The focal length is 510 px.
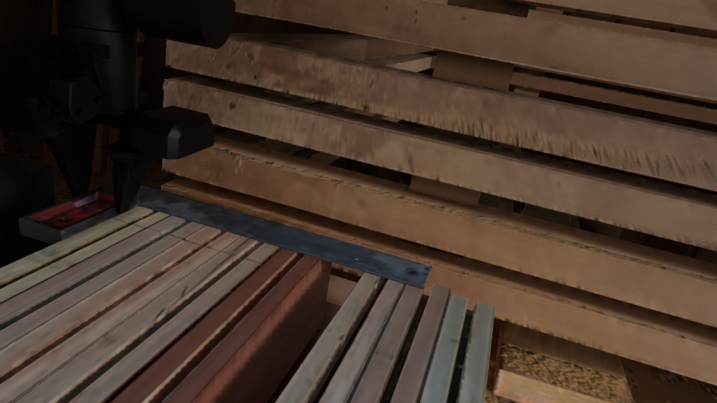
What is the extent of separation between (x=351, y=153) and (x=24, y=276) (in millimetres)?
375

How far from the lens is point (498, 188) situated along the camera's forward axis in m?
0.587

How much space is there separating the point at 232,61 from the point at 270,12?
8.5 centimetres

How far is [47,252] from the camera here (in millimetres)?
378

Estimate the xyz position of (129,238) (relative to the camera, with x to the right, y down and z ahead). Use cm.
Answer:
(-18.7, 3.1, 41.7)

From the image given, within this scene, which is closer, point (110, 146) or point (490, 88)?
point (110, 146)

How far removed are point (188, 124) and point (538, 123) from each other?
0.364 m

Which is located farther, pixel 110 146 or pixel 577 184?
pixel 577 184

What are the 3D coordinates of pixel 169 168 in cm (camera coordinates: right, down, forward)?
(-26.8, -4.7, 72.1)

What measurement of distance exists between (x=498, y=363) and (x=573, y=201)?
210 mm

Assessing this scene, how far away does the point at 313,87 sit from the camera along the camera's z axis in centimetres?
62.7

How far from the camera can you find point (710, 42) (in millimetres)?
1637

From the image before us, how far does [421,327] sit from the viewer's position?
0.365 meters

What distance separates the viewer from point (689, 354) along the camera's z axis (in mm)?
570

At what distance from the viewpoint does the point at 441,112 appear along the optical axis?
0.584 m

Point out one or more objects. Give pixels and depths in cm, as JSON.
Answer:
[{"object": "slat", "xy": [141, 290], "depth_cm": 35.3}, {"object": "try square", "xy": [315, 248], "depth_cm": 45.1}]

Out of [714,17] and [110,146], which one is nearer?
[110,146]

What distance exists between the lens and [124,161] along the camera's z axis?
413 mm
